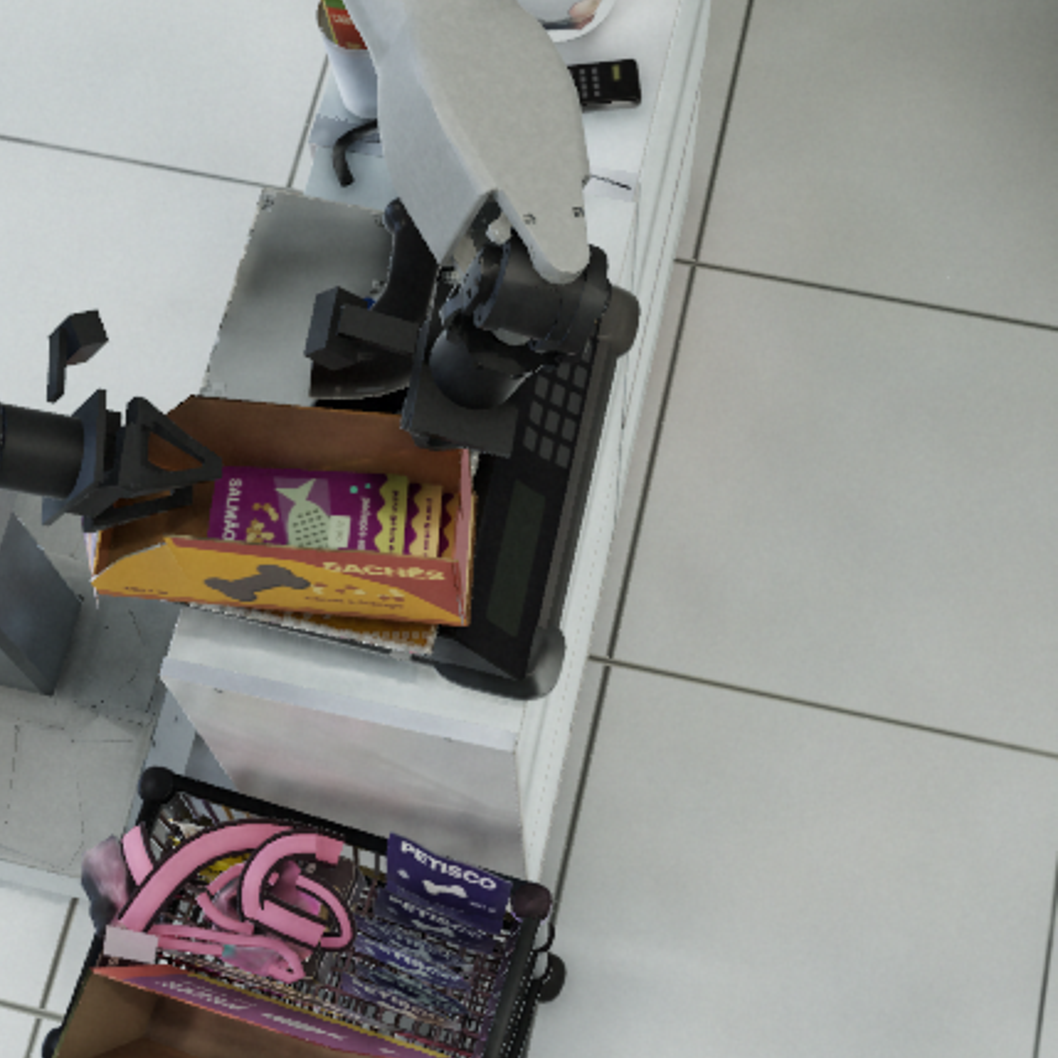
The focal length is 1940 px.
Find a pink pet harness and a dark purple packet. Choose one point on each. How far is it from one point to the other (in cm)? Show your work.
Pink pet harness: at (272, 940), depth ~ 171.8 cm
Dark purple packet: at (395, 913), depth ~ 179.1 cm
Gap in the image plane ~ 10.8 cm
Depth gap = 179.1 - 171.8 = 7.3 cm
Total distance = sqrt(gap in the image plane**2 + depth gap**2) = sqrt(10.8**2 + 7.3**2) = 13.0 cm
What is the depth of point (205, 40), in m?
2.785
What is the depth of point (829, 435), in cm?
250.8
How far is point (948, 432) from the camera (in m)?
2.498
